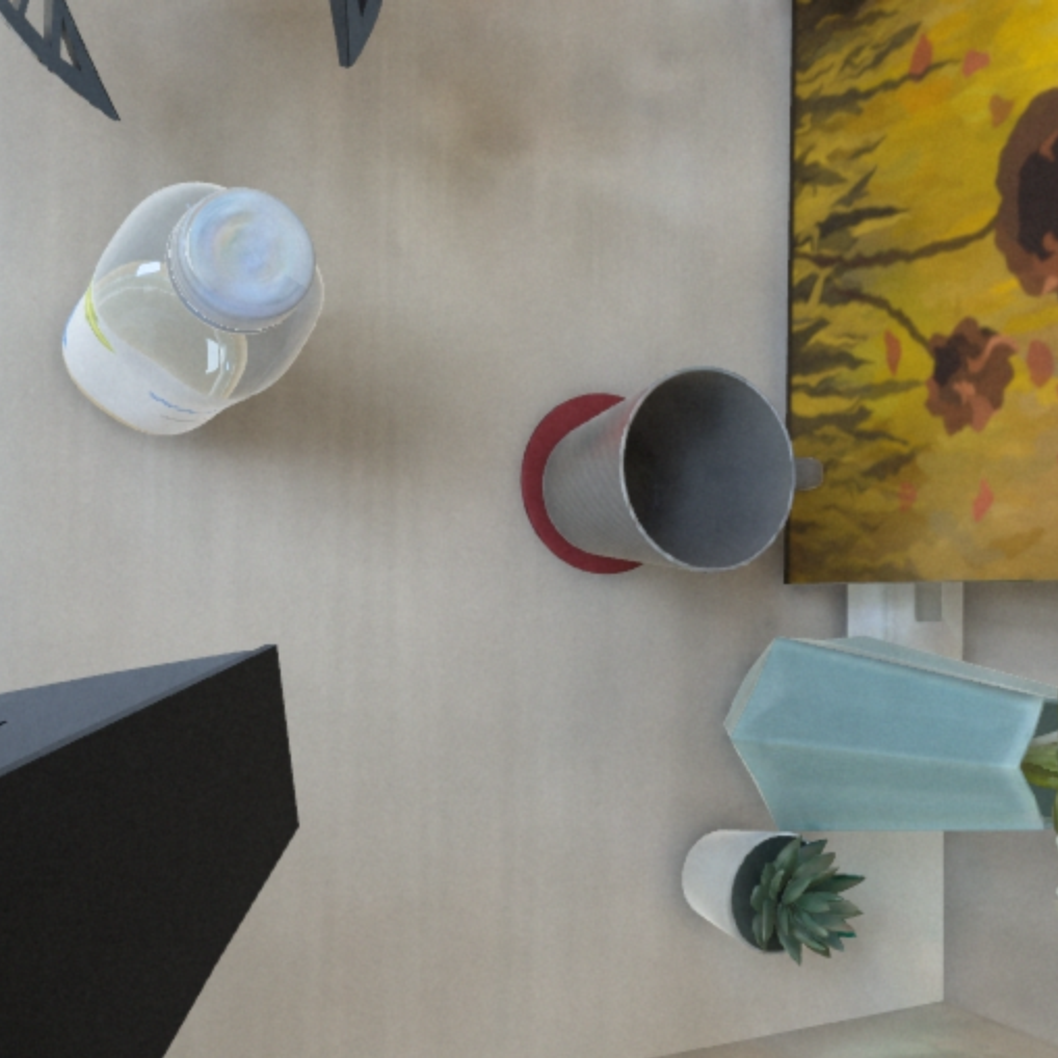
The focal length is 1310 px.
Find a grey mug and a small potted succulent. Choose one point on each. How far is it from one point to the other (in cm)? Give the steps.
Grey mug: pixel (653, 474), depth ≈ 65.4 cm
Small potted succulent: pixel (753, 869), depth ≈ 62.4 cm
Difference in the image plane ≈ 19.6 cm
Depth difference = 65.4 − 62.4 = 3.0 cm
Distance = √(difference in the image plane² + depth difference²) = √(19.6² + 3.0²) = 19.8 cm
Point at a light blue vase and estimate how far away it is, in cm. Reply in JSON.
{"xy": [917, 741], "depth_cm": 55.4}
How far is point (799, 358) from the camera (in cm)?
69.7
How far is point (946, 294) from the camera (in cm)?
62.6
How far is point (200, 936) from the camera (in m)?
0.065
